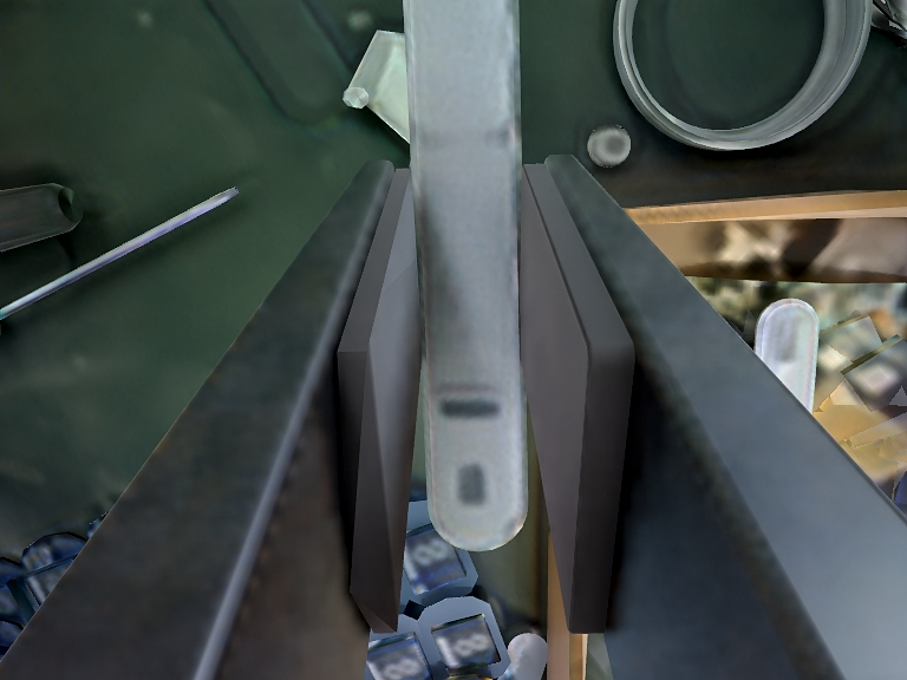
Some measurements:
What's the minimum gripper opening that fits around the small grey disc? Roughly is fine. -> roughly 1 centimeter
